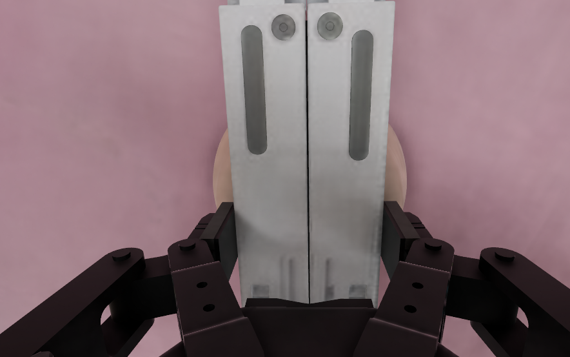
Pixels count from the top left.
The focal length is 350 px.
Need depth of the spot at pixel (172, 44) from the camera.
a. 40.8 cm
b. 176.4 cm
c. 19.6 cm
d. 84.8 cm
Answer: c. 19.6 cm
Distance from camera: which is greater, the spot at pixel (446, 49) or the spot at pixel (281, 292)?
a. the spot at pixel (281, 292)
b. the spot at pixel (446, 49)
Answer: b. the spot at pixel (446, 49)
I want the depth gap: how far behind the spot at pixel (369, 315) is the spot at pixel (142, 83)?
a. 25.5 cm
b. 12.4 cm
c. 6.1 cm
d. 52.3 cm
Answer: b. 12.4 cm
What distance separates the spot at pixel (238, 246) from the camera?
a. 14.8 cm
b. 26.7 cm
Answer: a. 14.8 cm
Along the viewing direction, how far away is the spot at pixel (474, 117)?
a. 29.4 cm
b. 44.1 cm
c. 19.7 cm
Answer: c. 19.7 cm
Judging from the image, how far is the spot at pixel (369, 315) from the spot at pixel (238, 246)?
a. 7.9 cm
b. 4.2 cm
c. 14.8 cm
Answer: a. 7.9 cm
